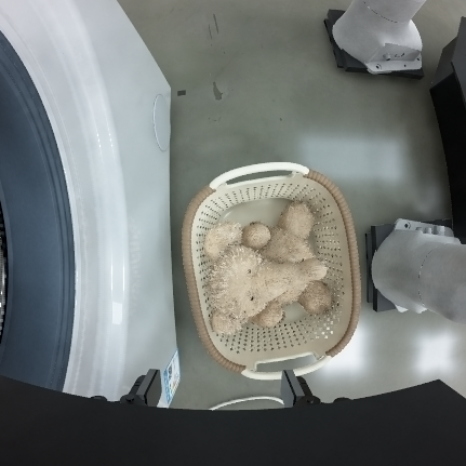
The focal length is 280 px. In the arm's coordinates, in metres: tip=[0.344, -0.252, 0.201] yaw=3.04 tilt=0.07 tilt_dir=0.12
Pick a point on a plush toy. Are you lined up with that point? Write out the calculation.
Plush toy: pixel (264, 274)
Where the gripper would land: (232, 304)
Offset right in the picture: about 0.043 m
Offset up in the picture: about 0.043 m
Picture right, in the arm's axes = (cos(yaw), sin(yaw)) = (cos(3.04), sin(3.04)) = (-0.995, 0.101)
Picture up, in the arm's axes = (-sin(yaw), cos(yaw)) = (-0.101, -0.995)
Move = offset right * picture right + offset up * picture up = 0.043 * (-0.995, 0.101) + 0.043 * (-0.101, -0.995) = (-0.047, -0.038) m
New position = tip + move = (0.344, -0.252) + (-0.047, -0.038) = (0.297, -0.290) m
Distance to move = sqrt((-0.047)^2 + (-0.038)^2) = 0.060 m
Lined up (within 0.02 m)? 0.060 >= 0.02, so no
